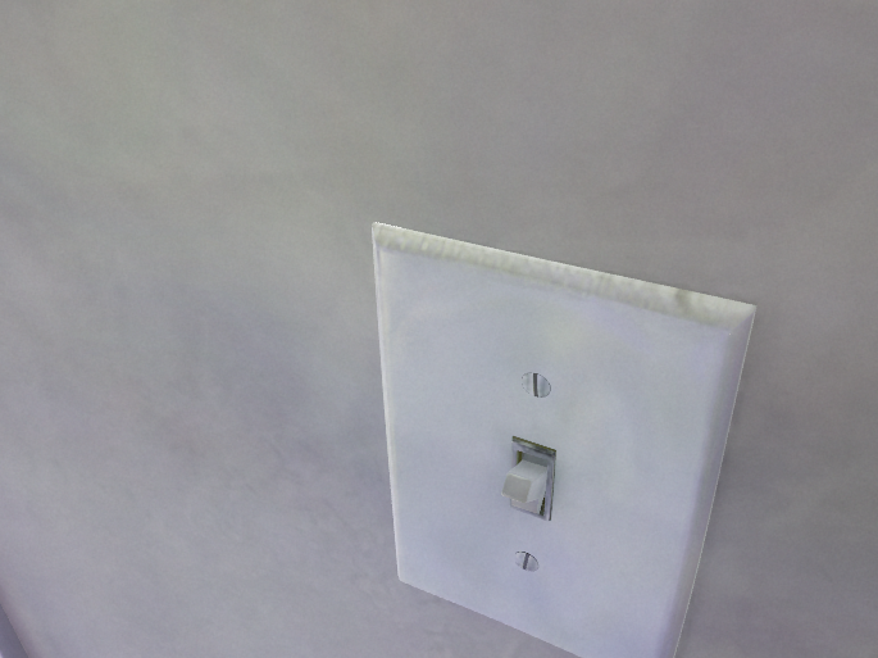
The light switch seen at [619, 389] lies at a distance from the light switch toggle seen at [526, 491] of about 3.3 centimeters.
The width of the light switch seen at [619, 389] is 8.0 centimeters.
The camera is separated from the light switch toggle by 21.0 centimeters.
